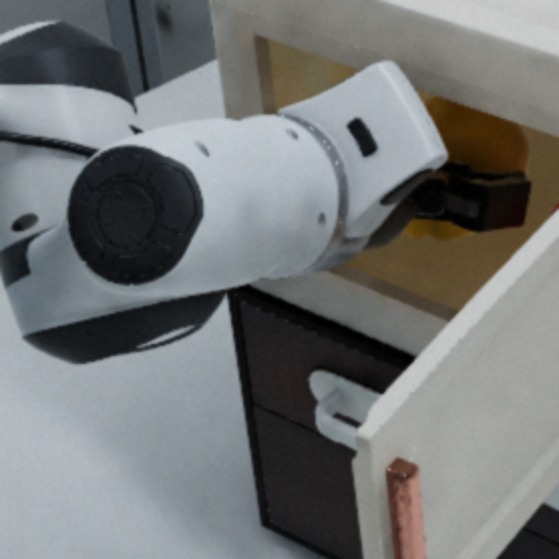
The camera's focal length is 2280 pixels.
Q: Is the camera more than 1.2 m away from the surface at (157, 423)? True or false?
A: true
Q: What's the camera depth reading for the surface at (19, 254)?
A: 1.19 m
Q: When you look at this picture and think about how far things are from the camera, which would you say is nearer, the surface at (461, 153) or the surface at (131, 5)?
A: the surface at (461, 153)
